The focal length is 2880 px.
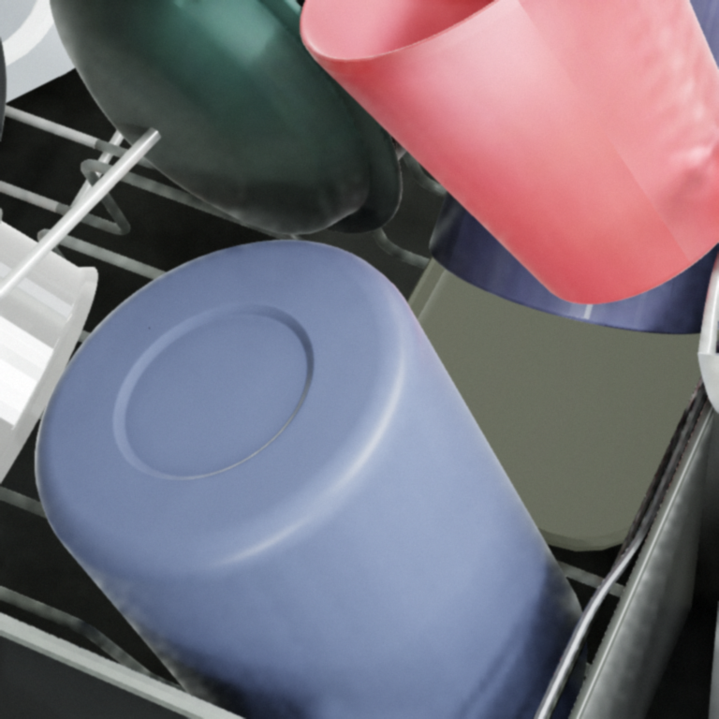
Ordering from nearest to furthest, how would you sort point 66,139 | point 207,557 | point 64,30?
point 207,557 < point 64,30 < point 66,139

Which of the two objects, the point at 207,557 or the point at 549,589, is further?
the point at 549,589

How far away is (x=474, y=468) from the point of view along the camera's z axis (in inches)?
24.09

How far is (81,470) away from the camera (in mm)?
601

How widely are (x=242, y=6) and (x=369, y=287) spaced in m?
0.072

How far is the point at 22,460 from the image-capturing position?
0.799 metres

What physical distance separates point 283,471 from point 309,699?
0.194ft

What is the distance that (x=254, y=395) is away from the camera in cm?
59.7

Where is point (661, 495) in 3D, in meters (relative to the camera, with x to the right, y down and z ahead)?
(0.065, 0.029, 0.621)

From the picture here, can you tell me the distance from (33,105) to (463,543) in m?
0.302

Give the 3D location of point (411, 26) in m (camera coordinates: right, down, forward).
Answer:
(0.012, -0.074, 0.642)

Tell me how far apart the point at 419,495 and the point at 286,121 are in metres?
0.096

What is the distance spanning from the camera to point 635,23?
0.588 meters

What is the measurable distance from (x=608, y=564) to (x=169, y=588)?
217 millimetres

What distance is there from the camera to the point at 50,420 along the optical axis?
61.5cm

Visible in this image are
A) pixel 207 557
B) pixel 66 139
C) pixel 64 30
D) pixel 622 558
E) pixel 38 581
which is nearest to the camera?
pixel 207 557

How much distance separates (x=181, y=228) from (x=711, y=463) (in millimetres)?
237

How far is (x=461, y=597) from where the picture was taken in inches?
24.04

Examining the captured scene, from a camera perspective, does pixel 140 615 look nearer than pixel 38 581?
Yes

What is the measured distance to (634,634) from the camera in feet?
2.055

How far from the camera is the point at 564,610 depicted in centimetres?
65.6

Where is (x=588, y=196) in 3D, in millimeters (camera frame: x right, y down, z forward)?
(48, -34, 603)

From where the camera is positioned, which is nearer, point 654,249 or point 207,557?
point 207,557
